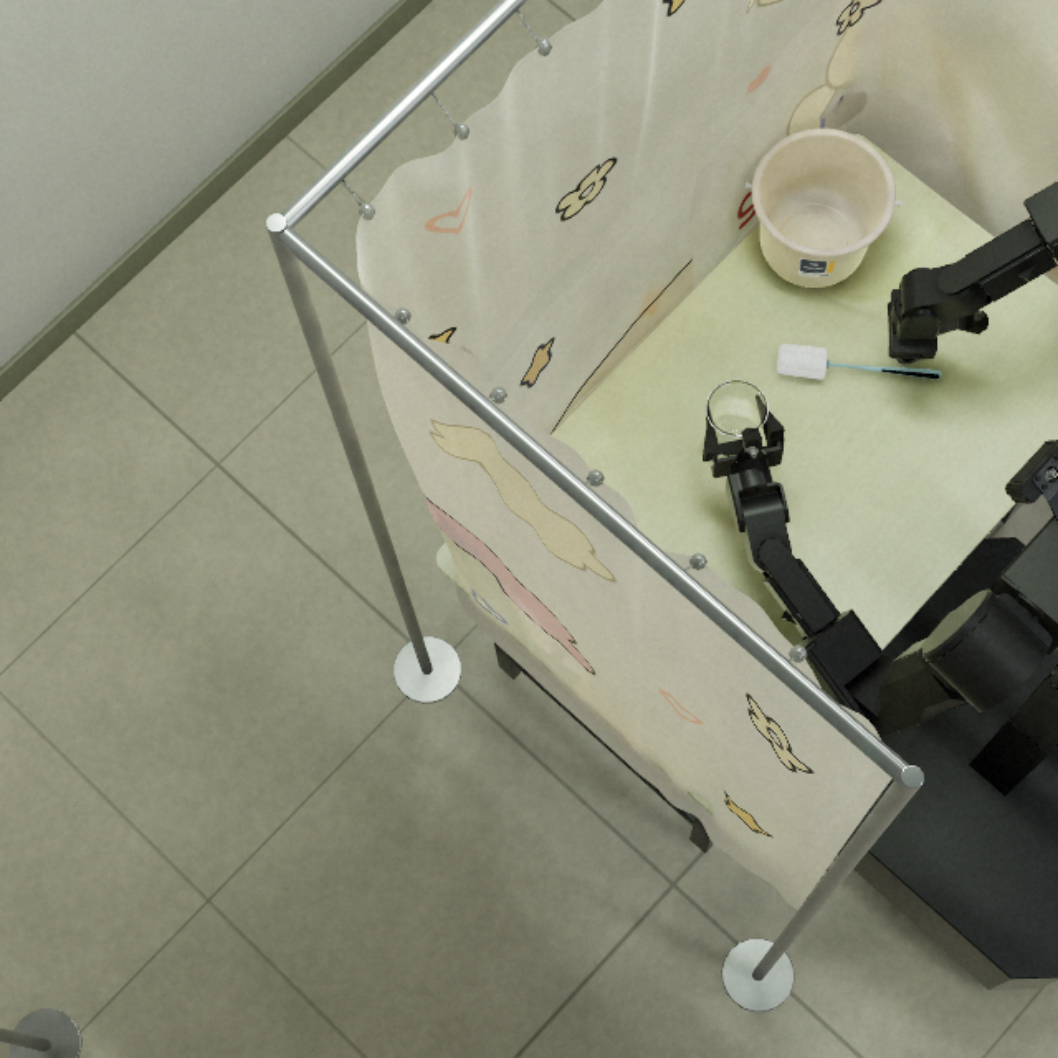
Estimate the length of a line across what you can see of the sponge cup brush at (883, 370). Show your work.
True size ≈ 25.5 cm
Edges: (778, 358), (940, 378)
Apparent size = √((940 − 778)² + (378 − 358)²) = 163 px
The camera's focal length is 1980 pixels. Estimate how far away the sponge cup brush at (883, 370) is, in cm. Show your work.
Depth = focal length × true size ÷ apparent size = 1980 × 25.5 ÷ 163 = 309.8 cm
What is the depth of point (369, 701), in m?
3.726
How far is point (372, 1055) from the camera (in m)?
3.525
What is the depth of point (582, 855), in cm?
362.3
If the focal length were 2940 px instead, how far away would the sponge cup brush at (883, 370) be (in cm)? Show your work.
Depth = focal length × true size ÷ apparent size = 2940 × 25.5 ÷ 163 = 459.9 cm
